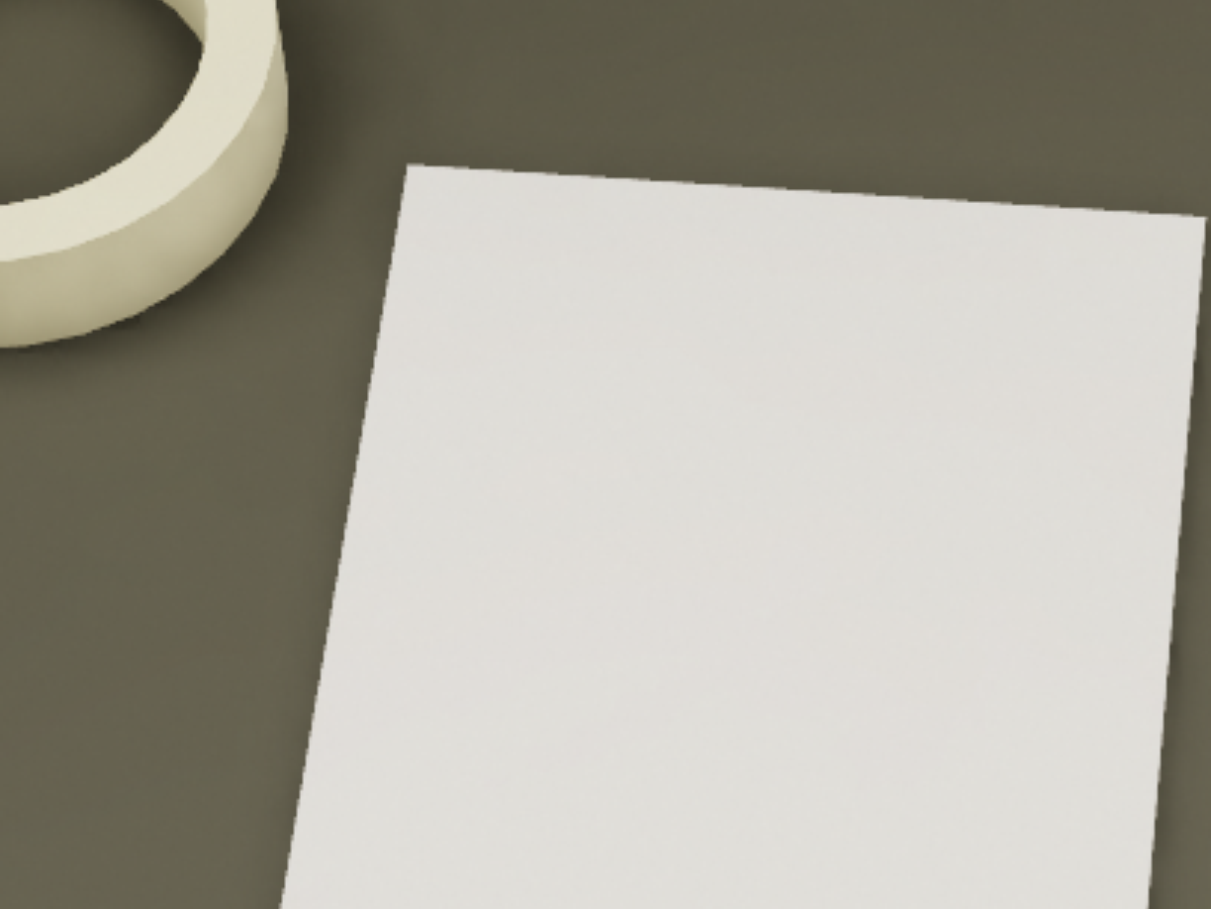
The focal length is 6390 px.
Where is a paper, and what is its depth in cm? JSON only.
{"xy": [782, 845], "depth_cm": 104.3}
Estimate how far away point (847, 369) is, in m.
1.09
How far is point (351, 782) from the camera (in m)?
1.05
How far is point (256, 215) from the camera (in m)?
1.12
